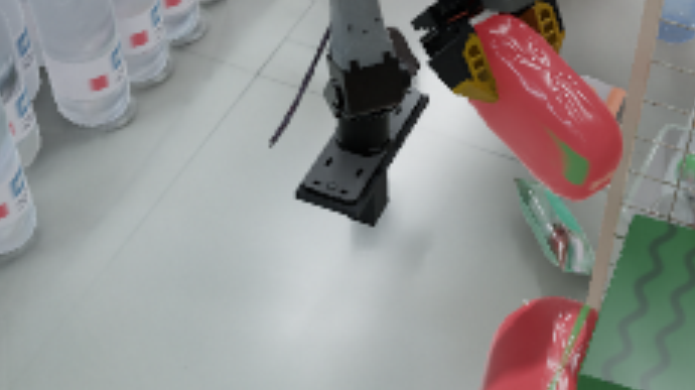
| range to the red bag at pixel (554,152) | 1.19 metres |
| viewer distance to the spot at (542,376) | 1.34 metres |
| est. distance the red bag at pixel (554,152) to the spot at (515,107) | 0.05 metres |
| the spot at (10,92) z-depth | 1.78 metres |
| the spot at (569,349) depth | 1.36 metres |
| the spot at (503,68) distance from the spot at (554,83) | 0.05 metres |
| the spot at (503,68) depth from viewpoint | 1.20 metres |
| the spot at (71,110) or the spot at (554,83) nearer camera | The spot at (554,83) |
